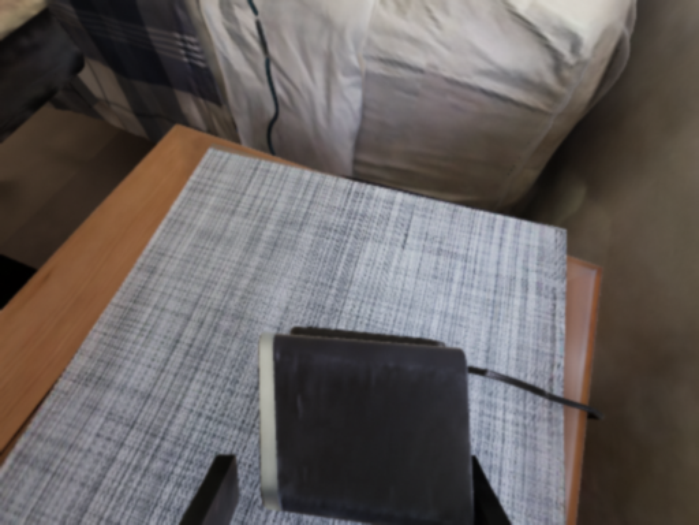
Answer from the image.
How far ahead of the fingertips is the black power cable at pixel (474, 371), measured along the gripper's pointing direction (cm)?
4.4 cm
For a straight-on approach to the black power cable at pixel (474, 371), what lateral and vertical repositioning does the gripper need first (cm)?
Right: 7.2 cm / up: 1.3 cm
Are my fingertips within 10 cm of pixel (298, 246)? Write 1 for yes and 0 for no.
0
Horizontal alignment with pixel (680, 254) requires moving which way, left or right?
Right
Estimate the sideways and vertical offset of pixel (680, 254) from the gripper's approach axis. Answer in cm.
Right: 30.3 cm / up: 6.4 cm
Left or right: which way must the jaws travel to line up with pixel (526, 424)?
Right
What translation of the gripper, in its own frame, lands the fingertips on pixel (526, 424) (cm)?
Right: 11.3 cm / down: 3.0 cm / forward: 5.6 cm
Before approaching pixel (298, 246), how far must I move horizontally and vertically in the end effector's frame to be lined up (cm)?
Left: 4.1 cm / up: 7.4 cm
